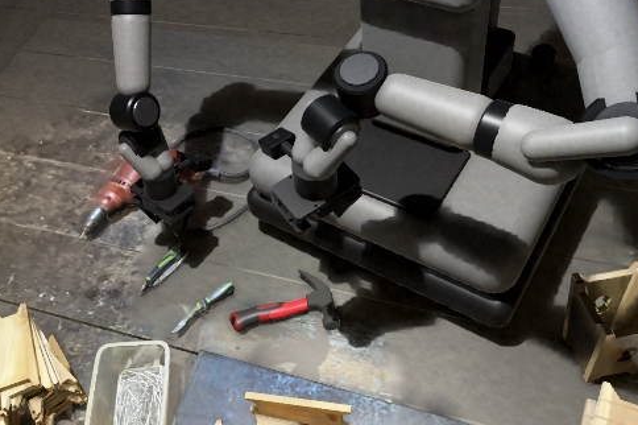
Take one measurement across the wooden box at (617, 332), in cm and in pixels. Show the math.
True span ≈ 15.5 cm
Edge pixels: (606, 271), (625, 372)
Span in the image = √((625 − 606)² + (372 − 271)²) = 103 px
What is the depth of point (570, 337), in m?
1.052
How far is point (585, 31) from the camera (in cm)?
65.7
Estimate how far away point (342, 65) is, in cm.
80.1
